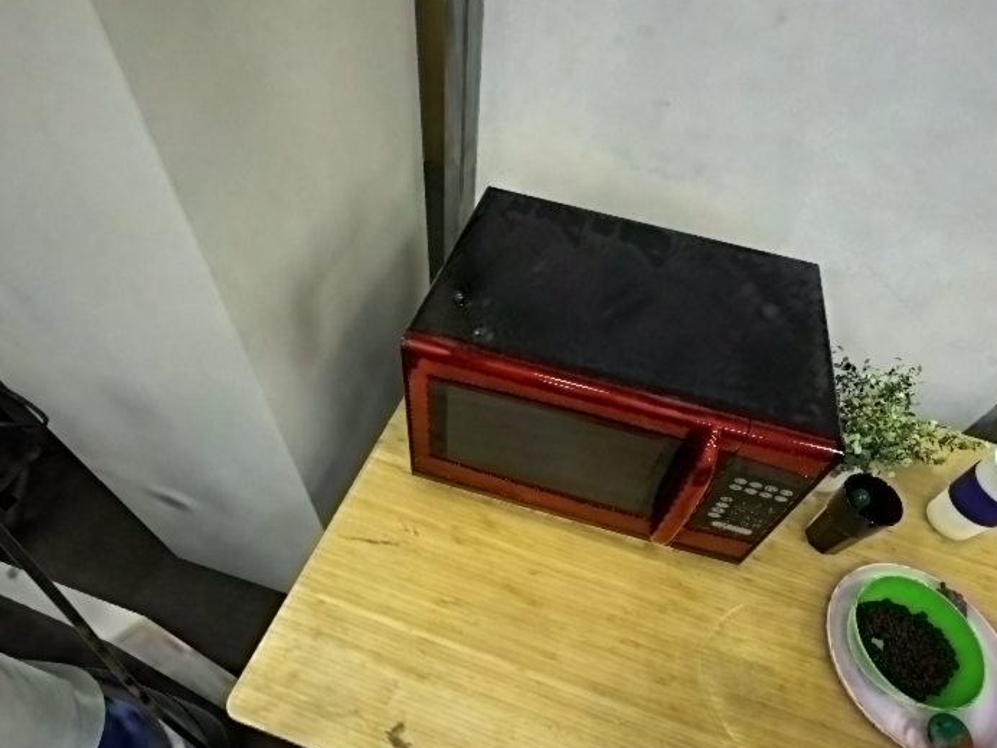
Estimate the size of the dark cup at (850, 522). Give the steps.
True span ≈ 14.1 cm
Edge pixels: (820, 553), (888, 484)
Span in pixels = √((888 − 820)² + (553 − 484)²) = 97 px
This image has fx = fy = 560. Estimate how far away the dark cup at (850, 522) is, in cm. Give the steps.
Distance = focal length × true span ÷ span in pixels = 560 × 14.1 ÷ 97 = 81.4 cm
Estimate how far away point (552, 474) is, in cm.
71.9
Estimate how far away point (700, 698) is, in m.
0.688
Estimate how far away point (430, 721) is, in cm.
64.5
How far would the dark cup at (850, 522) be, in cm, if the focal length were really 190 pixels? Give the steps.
Distance = focal length × true span ÷ span in pixels = 190 × 14.1 ÷ 97 = 27.6 cm
